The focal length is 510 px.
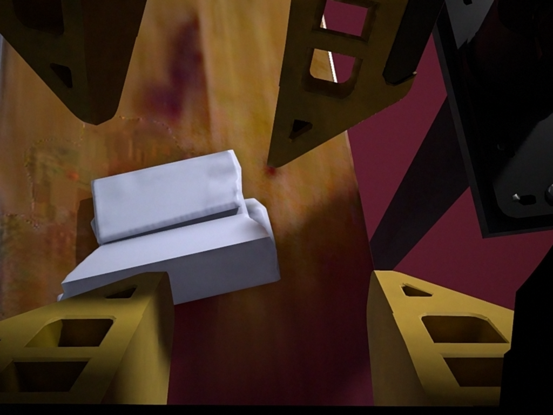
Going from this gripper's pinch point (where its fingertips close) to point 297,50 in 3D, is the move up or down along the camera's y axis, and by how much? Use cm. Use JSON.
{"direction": "up", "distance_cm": 4.6}

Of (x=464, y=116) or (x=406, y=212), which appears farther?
(x=406, y=212)

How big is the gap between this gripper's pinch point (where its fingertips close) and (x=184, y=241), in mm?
194

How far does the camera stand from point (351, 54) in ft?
0.316

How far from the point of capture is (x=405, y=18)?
9.0cm

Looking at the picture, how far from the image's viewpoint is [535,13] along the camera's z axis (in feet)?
0.721

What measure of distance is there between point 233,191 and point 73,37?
22.0cm

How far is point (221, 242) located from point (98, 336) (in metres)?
0.198

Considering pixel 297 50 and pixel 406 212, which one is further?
pixel 406 212

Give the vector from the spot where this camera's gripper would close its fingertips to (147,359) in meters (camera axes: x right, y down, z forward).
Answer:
(-0.020, 0.009, -0.021)

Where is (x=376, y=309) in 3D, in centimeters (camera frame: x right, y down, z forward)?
(1.9, 2.0, 9.9)

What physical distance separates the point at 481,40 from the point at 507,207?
0.326 ft

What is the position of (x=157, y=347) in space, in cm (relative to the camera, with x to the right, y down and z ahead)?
(-2.2, 2.6, 9.4)

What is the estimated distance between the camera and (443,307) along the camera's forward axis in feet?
0.282

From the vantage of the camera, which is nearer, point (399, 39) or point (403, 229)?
point (399, 39)

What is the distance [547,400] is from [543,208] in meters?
0.316

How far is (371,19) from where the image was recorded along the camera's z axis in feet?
0.334

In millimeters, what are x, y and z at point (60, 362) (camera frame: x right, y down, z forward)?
(-30, 22, 71)

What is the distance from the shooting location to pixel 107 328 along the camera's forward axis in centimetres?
8.5

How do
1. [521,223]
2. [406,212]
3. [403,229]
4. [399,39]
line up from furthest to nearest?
1. [403,229]
2. [406,212]
3. [521,223]
4. [399,39]

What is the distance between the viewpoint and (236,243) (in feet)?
0.920

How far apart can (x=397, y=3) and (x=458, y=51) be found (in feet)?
0.879

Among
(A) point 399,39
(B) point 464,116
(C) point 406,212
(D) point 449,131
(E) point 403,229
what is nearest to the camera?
(A) point 399,39

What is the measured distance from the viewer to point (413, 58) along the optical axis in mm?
95

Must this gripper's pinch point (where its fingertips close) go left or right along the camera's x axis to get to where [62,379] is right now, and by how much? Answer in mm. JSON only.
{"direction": "left", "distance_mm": 29}

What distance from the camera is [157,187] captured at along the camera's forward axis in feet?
1.078
